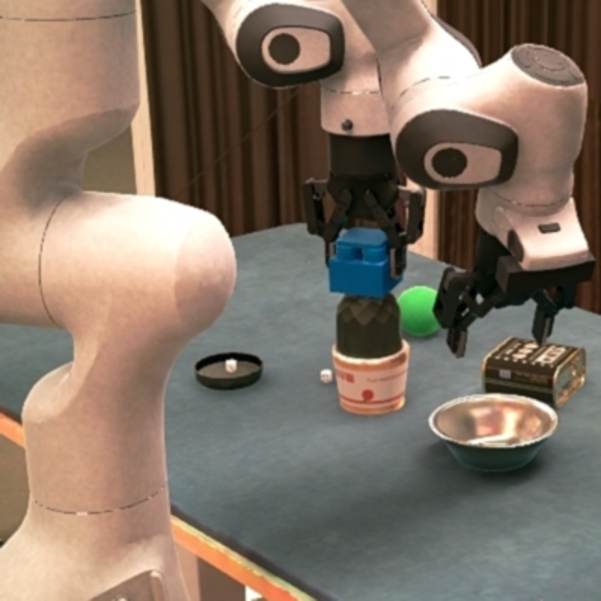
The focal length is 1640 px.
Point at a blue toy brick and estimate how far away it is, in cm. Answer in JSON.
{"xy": [371, 258], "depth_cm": 179.0}
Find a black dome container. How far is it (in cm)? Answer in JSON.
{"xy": [369, 323], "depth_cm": 181.4}
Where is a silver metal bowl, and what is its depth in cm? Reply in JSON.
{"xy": [466, 422], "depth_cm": 177.8}
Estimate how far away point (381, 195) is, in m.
1.780
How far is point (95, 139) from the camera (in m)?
1.226
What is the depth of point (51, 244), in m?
1.233
